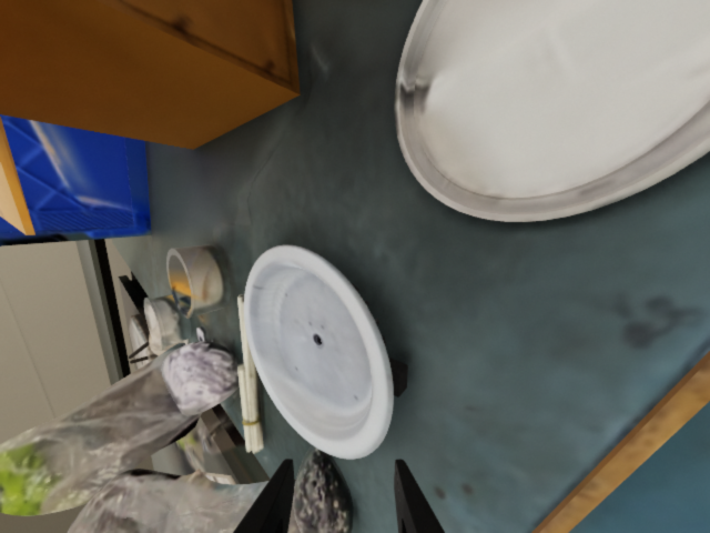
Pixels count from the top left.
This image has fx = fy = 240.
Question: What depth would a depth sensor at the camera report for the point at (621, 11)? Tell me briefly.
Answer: Roughly 7.9 centimetres.

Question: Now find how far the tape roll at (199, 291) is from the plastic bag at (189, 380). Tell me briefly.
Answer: About 12.3 centimetres, straight-line.

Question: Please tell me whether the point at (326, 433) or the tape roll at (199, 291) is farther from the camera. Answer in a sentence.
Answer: The farther one is the tape roll at (199, 291).

